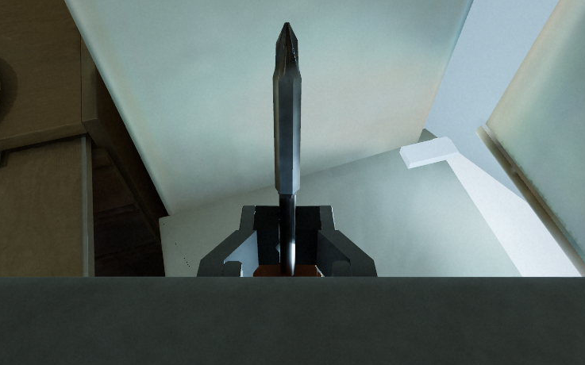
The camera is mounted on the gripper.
Say the depth of the dark brown furniture at (x=107, y=228). In cm, please.
82.4
How far do you reckon point (x=421, y=324) is from the dark brown furniture at (x=107, y=228), in cm?
82.2
From where this photo was taken, how far away is point (x=21, y=86), in cm?
66.3
is point (x=309, y=233) nearer to camera compared to point (x=106, y=195)
Answer yes or no.
yes
Along the optical axis, what's the offset from point (x=290, y=87) to point (x=38, y=2), in cm?
66.0
Can you tell how far point (x=19, y=80) is from the camera, in cm?
67.2
